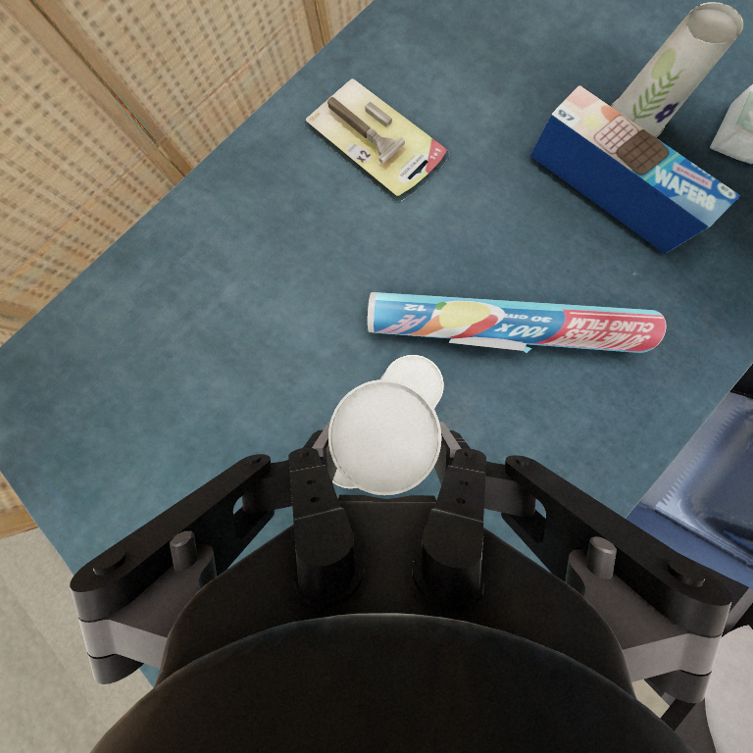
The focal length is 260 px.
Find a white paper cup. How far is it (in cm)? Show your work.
Location: (675, 77)
Endpoints: (660, 48), (701, 81)
Size in the image = √((701 − 660)² + (81 − 48)²) = 53 px
Real size ≈ 5.7 cm
Depth = focal length × real size ÷ size in the image = 260 × 5.7 ÷ 53 = 28.0 cm
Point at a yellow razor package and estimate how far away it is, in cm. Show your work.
Location: (382, 137)
Endpoints: (328, 99), (425, 175)
Size in the image = √((425 − 328)² + (175 − 99)²) = 123 px
Real size ≈ 16.9 cm
Depth = focal length × real size ÷ size in the image = 260 × 16.9 ÷ 123 = 35.7 cm
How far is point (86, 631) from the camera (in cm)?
5.4
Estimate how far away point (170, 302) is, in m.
0.346
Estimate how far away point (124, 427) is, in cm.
32.5
